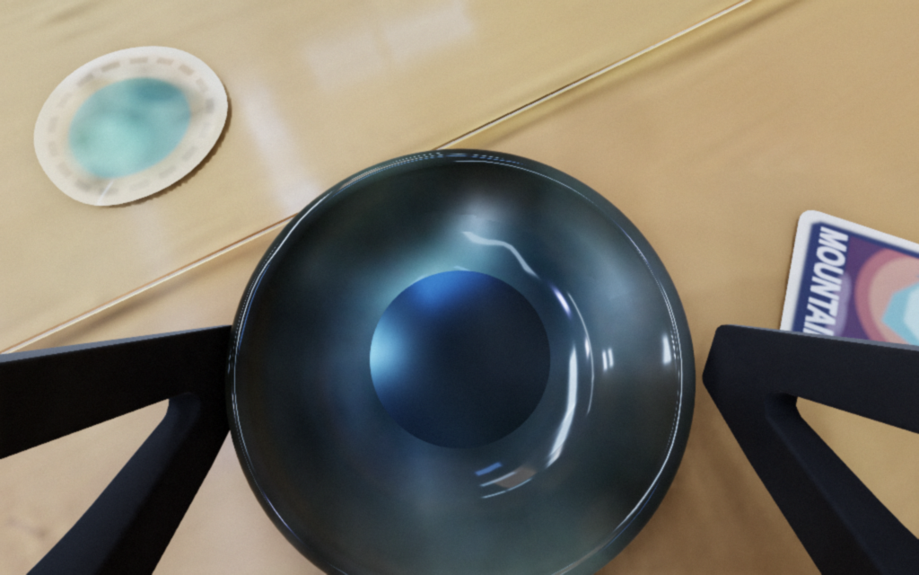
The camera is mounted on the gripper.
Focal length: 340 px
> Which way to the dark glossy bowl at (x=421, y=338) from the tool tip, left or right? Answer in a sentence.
To bring the tool in line with the dark glossy bowl at (x=421, y=338), nudge it left.
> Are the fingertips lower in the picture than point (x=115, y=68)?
Yes.
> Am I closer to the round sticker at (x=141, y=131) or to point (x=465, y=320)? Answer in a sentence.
Checking the round sticker at (x=141, y=131) against point (x=465, y=320), the one nearer my gripper is point (x=465, y=320).
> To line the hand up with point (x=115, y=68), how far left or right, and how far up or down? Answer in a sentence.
The horizontal and vertical correction to target point (x=115, y=68) is 0.126 metres left and 0.068 metres up.
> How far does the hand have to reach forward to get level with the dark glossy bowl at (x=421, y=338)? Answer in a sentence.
The approach depth from the fingertips to the dark glossy bowl at (x=421, y=338) is about 0.012 metres.
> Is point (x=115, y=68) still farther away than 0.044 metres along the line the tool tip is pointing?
Yes
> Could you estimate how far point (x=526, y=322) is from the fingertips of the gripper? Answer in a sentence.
The gap from the gripper tips to point (x=526, y=322) is around 0.020 metres.
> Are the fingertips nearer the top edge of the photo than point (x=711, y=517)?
Yes.
